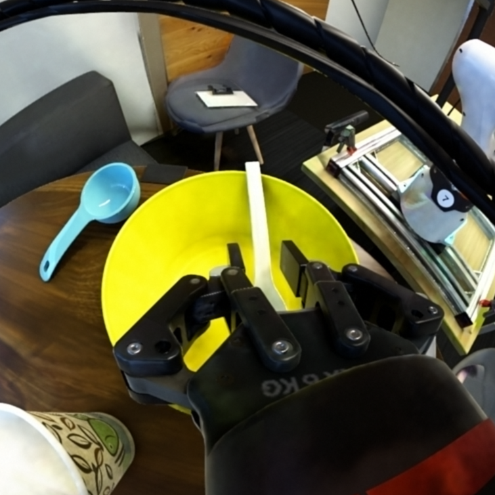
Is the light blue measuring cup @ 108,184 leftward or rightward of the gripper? Left
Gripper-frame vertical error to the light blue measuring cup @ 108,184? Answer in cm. 3 cm up
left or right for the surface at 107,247 Left
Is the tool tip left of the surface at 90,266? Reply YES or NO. NO
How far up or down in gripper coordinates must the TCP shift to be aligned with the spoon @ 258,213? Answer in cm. 2 cm up
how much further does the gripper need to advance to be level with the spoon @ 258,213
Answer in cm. 3 cm
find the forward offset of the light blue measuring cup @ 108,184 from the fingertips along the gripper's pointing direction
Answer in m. 0.12 m
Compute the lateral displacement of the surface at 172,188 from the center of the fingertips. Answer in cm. 6 cm to the left
